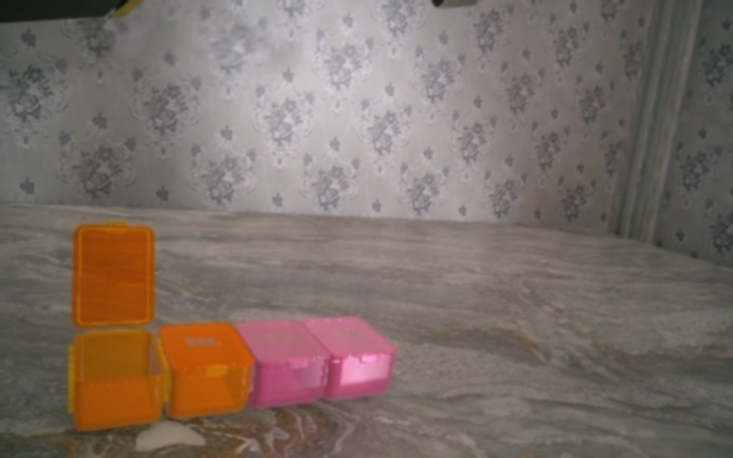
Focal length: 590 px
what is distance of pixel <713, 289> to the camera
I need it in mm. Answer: 505 mm
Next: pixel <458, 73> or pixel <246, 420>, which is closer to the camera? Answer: pixel <246, 420>
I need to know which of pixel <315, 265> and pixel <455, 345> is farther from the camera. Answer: pixel <315, 265>
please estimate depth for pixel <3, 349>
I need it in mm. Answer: 241 mm
